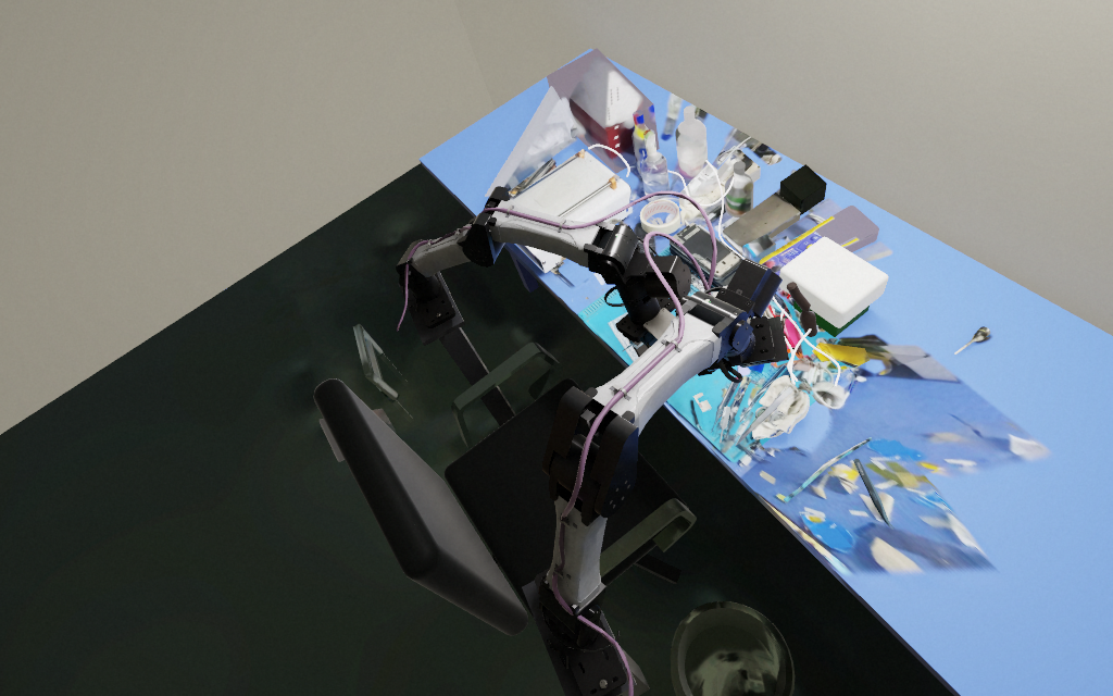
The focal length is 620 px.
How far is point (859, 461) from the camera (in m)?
1.02
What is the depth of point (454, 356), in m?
1.58
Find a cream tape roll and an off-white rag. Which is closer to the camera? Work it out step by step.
Cream tape roll: pixel (662, 208), depth ~ 142.7 cm
Off-white rag: pixel (790, 407), depth ~ 107.2 cm
Compare the depths: 107.2 < 142.7
Answer: off-white rag
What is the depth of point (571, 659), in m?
0.93
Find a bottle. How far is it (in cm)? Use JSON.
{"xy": [742, 204], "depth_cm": 133.9}
